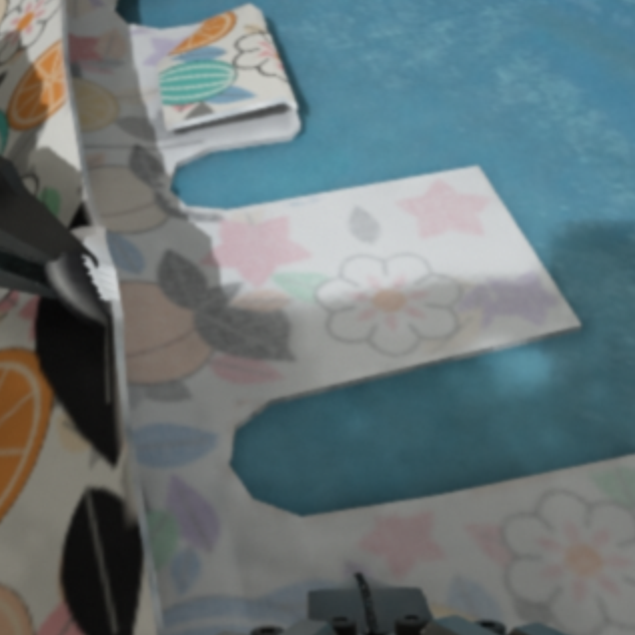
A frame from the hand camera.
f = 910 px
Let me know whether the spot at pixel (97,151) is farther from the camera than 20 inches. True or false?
False.
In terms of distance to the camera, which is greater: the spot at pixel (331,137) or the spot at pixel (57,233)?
The spot at pixel (331,137).
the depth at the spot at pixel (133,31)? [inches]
About 17.1 inches.
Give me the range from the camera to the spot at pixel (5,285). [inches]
About 9.6 inches.
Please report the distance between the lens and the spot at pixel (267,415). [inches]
About 11.2 inches.
